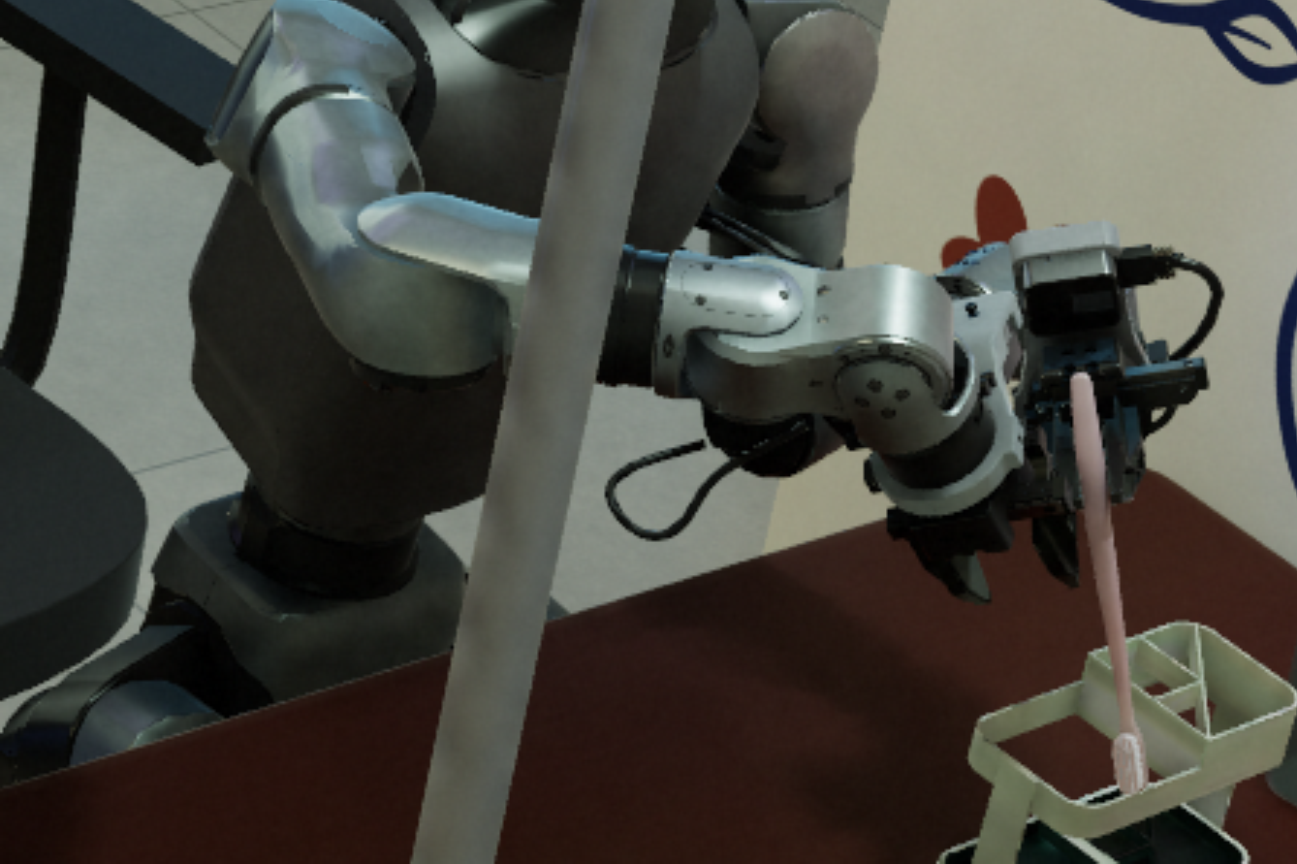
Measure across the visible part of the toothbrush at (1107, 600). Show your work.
Actual span ≈ 18.6 cm
Opposite edges: (1076, 372), (1134, 793)
Apparent span = sqrt((1134 - 1076)^2 + (793 - 372)^2) = 425 px
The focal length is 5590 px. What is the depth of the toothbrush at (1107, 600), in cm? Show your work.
Depth = focal length * actual span / apparent span = 5590 * 18.6 / 425 = 244.6 cm
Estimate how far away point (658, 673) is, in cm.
271.4
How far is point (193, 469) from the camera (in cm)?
420.5
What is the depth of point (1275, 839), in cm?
270.1
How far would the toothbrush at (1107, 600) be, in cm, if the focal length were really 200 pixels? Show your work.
Depth = focal length * actual span / apparent span = 200 * 18.6 / 425 = 8.8 cm
